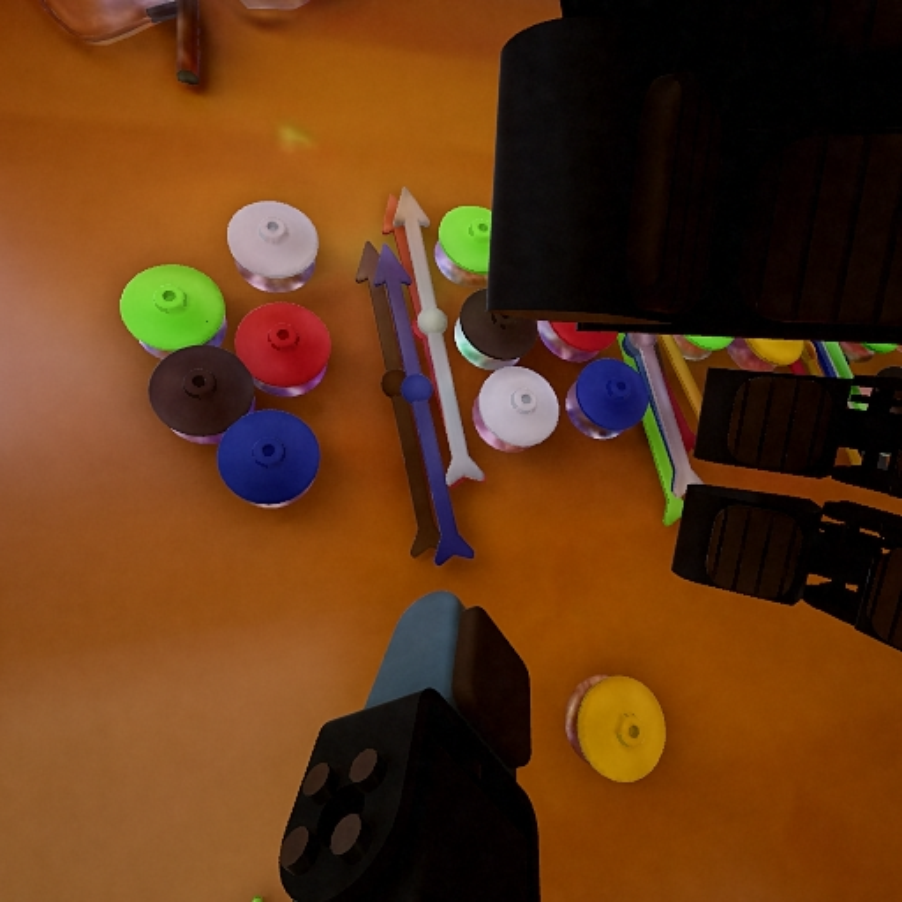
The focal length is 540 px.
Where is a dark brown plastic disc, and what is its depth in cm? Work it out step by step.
Position in the image: (219, 384)
Edge pixels: (164, 424), (238, 357)
Apparent size = sqrt((238 - 164)**2 + (424 - 357)**2) = 100 px
Real size ~ 2.4 cm
Depth = focal length * real size / apparent size = 540 * 2.4 / 100 = 13.0 cm
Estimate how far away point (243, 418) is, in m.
0.135
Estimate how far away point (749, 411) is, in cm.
10.5
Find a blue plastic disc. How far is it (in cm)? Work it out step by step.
Position in the image: (592, 399)
Edge pixels: (577, 428), (635, 370)
Apparent size = sqrt((635 - 577)**2 + (428 - 370)**2) = 82 px
Real size ~ 2.5 cm
Depth = focal length * real size / apparent size = 540 * 2.5 / 82 = 16.5 cm
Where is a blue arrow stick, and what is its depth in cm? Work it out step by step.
Position in the image: (420, 395)
Edge pixels: (385, 243), (453, 554)
Apparent size = sqrt((453 - 385)**2 + (554 - 243)**2) = 318 px
Real size ~ 9.6 cm
Depth = focal length * real size / apparent size = 540 * 9.6 / 318 = 16.3 cm
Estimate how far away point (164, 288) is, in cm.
13.5
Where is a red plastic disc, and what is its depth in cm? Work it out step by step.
Position in the image: (291, 330)
Edge pixels: (260, 306), (310, 388)
Apparent size = sqrt((310 - 260)**2 + (388 - 306)**2) = 96 px
Real size ~ 2.5 cm
Depth = focal length * real size / apparent size = 540 * 2.5 / 96 = 14.1 cm
